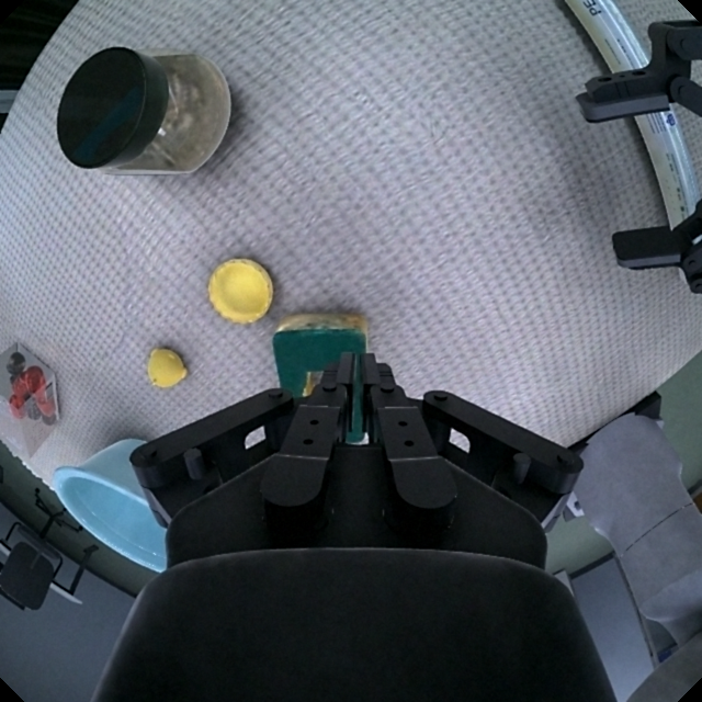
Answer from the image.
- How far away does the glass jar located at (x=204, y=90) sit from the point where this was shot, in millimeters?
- About 123 millimeters from the camera.
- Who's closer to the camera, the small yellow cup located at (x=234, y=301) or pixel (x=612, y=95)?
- That's pixel (x=612, y=95).
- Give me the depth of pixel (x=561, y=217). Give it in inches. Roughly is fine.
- Its depth is about 8 inches.
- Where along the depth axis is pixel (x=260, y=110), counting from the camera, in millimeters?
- 177 millimeters or so.
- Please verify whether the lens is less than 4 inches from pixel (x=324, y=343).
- Nope.
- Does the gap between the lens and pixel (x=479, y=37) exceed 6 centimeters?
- Yep.
